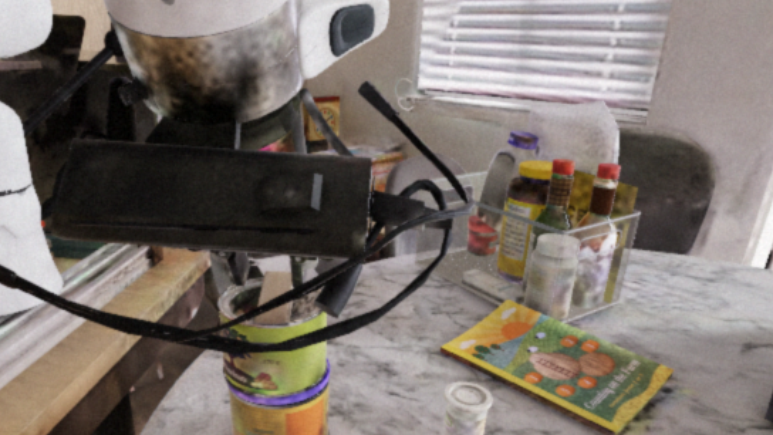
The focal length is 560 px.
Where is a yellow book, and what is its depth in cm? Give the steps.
Position in the image: (587, 374)
Edge pixels: (480, 322), (644, 405)
Span in the image = sqrt((644 - 480)**2 + (405 - 322)**2) = 184 px
Physical span ~ 18.8 cm
Distance from the camera = focal length * physical span / span in the image = 560 * 18.8 / 184 = 57.2 cm
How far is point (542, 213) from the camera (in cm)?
70.4
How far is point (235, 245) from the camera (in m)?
0.241
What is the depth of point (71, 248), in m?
0.955
